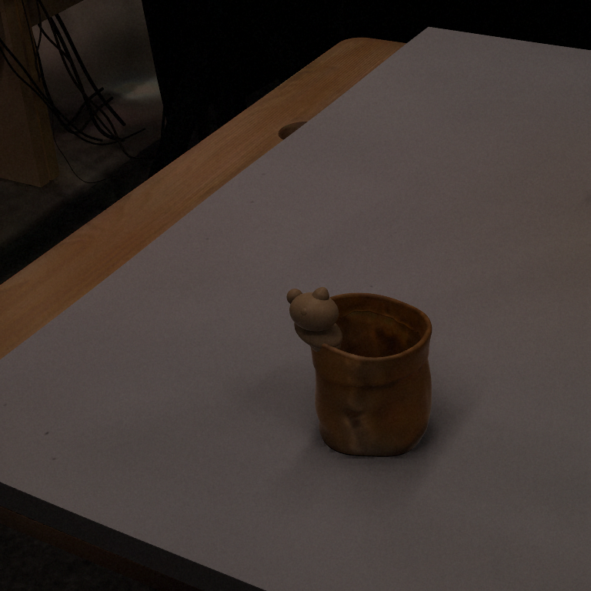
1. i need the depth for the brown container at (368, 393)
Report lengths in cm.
71.0
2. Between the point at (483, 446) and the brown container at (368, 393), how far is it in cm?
8.4
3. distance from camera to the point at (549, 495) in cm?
69.4
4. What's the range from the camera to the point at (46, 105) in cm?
231.8
